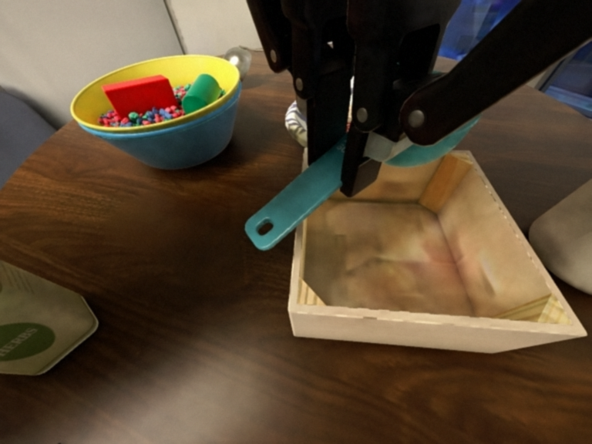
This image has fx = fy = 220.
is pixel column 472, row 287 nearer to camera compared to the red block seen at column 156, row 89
Yes
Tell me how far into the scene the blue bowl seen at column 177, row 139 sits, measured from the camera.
214 mm
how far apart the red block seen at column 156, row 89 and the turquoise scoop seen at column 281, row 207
225 mm
